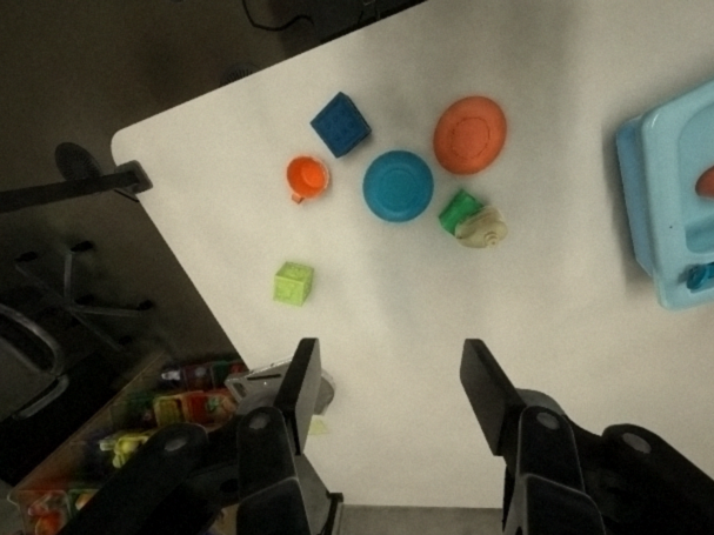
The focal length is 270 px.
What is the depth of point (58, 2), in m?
0.909
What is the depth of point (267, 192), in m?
0.459
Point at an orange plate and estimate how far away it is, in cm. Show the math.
Location: (472, 140)
Opposite edges: (445, 111), (493, 159)
Apparent span = √((493 − 445)² + (159 − 111)²) = 68 px
Actual span ≈ 9.4 cm
Distance from the camera = focal length × actual span ÷ apparent span = 270 × 9.4 ÷ 68 = 37.3 cm
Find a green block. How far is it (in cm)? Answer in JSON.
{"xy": [471, 205], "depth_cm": 37.7}
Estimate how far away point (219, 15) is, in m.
0.871
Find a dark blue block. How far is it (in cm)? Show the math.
Location: (344, 118)
Opposite edges: (321, 139), (358, 110)
Apparent span = √((358 − 321)² + (139 − 110)²) = 47 px
Actual span ≈ 6.2 cm
Distance from the camera = focal length × actual span ÷ apparent span = 270 × 6.2 ÷ 47 = 35.6 cm
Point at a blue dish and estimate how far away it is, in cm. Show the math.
Location: (401, 181)
Opposite edges: (398, 150), (398, 222)
Apparent span = 222 − 150 = 72 px
Actual span ≈ 9.6 cm
Distance from the camera = focal length × actual span ÷ apparent span = 270 × 9.6 ÷ 72 = 36.0 cm
